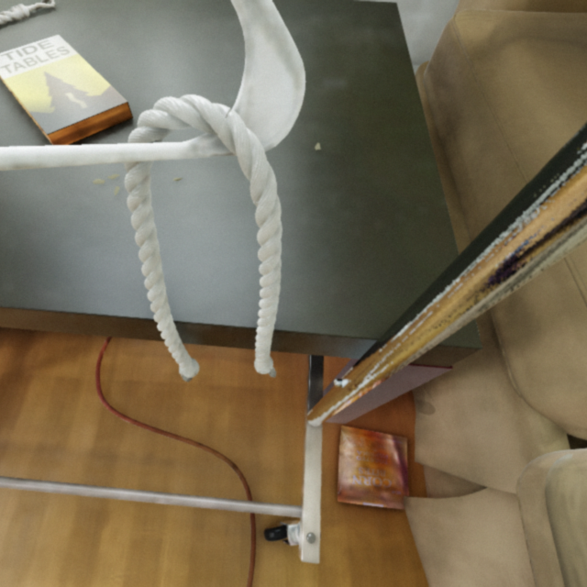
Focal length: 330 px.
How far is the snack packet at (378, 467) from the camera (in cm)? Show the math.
True span ≈ 12.3 cm
Opposite edges: (338, 463), (407, 471)
Span in the image = √((407 - 338)² + (471 - 463)²) = 69 px
Depth = focal length · true span / span in the image = 330 · 12.3 / 69 = 58.8 cm
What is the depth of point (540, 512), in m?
0.29
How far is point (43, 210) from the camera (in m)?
0.31
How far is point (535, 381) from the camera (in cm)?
33.0
